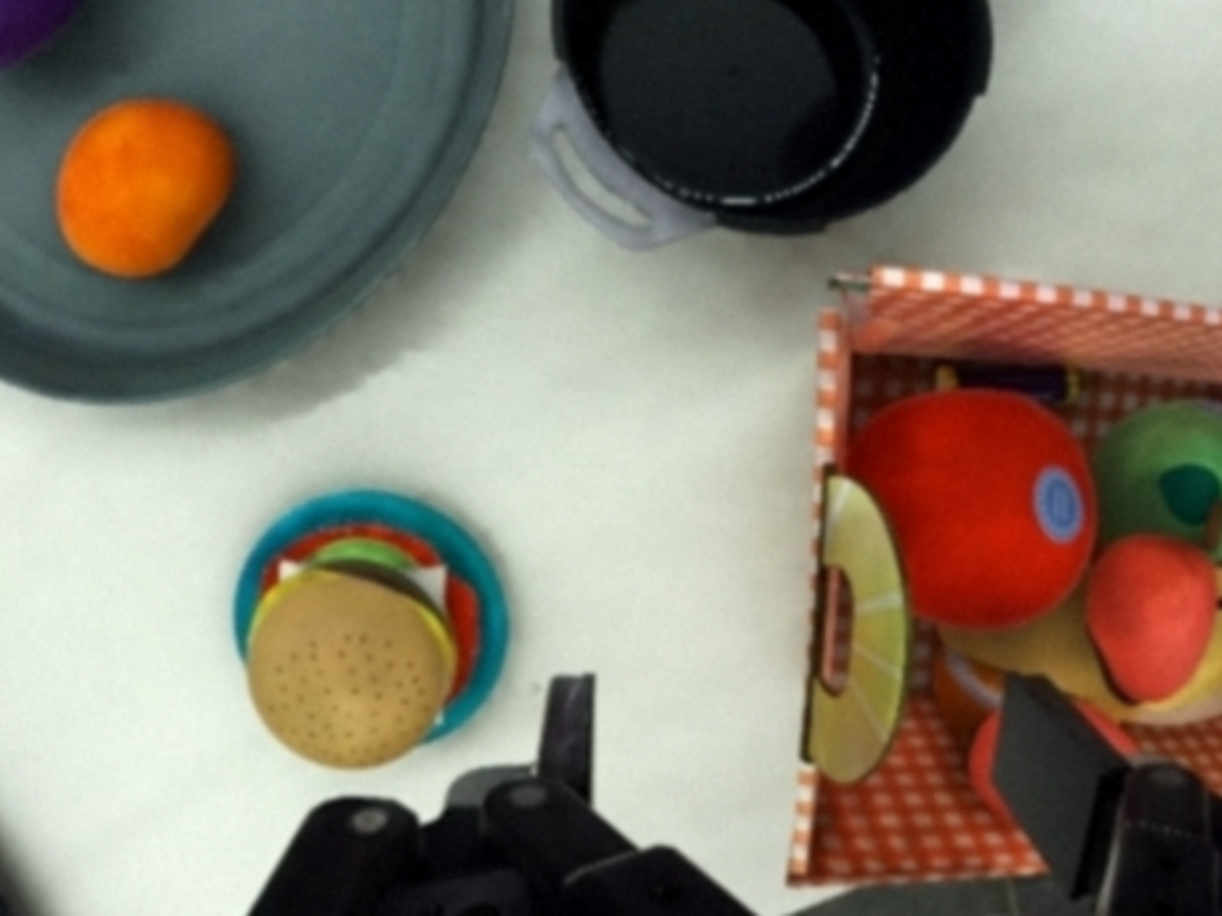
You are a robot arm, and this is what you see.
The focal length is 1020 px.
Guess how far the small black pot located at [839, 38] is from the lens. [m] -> I'd say 0.304 meters.
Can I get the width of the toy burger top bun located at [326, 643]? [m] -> About 0.064 meters across.
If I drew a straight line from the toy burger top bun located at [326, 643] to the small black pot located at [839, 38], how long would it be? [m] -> 0.258 meters
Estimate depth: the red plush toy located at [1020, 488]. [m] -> About 0.274 meters.
